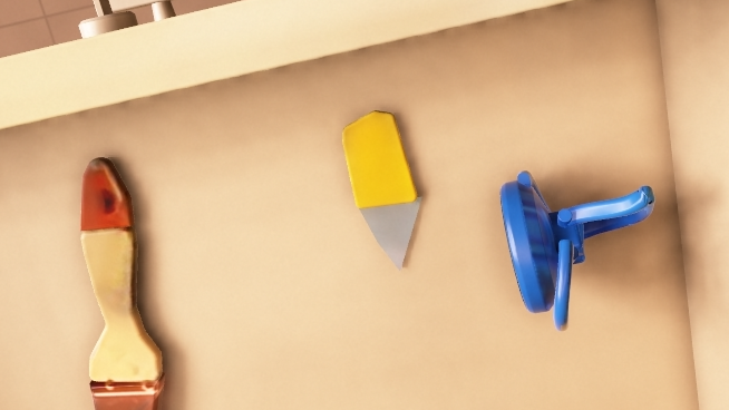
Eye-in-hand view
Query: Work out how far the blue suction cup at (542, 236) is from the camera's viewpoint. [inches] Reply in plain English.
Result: Looking through the camera, the blue suction cup at (542, 236) is about 10.1 inches away.
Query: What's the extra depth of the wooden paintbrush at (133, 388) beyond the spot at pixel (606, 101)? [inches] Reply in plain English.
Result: The additional distance from the camera to the wooden paintbrush at (133, 388), beyond the spot at pixel (606, 101), is 1.7 inches.
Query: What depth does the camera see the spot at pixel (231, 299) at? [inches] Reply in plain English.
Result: The depth at the spot at pixel (231, 299) is 13.0 inches.
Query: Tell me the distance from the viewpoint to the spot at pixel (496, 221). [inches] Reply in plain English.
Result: Along the camera's viewing axis, the spot at pixel (496, 221) is 12.2 inches out.
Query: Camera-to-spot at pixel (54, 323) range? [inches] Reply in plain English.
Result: The depth at the spot at pixel (54, 323) is 13.4 inches.
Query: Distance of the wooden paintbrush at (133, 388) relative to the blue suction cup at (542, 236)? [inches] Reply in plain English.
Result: The distance from the blue suction cup at (542, 236) to the wooden paintbrush at (133, 388) is 8.4 inches.
